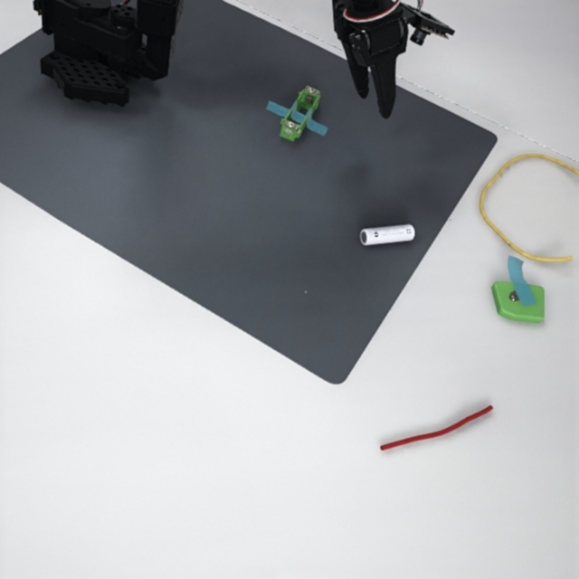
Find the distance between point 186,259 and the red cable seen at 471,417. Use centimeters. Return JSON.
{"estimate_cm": 26}
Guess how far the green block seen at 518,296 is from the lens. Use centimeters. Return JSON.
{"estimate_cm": 61}
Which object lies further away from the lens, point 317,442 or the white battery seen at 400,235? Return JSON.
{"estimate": "white battery seen at 400,235"}
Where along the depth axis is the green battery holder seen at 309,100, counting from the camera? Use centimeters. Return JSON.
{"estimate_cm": 73}
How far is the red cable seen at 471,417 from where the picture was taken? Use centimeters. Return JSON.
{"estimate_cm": 52}
